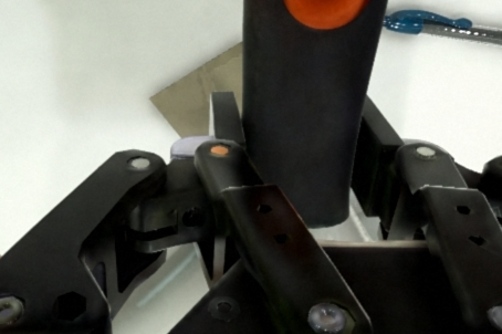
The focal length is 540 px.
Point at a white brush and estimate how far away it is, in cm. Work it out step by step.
Pixel: (290, 64)
Edge pixels: (243, 12), (382, 27)
Span in the image = √((382 - 243)² + (27 - 12)²) = 140 px
Actual span ≈ 3.4 cm
Distance from the camera = focal length × actual span / span in the image = 540 × 3.4 / 140 = 13.1 cm
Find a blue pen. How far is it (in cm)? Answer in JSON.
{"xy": [462, 30], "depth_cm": 30.1}
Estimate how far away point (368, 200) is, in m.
0.142
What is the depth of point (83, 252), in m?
0.093
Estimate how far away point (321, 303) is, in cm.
7.5
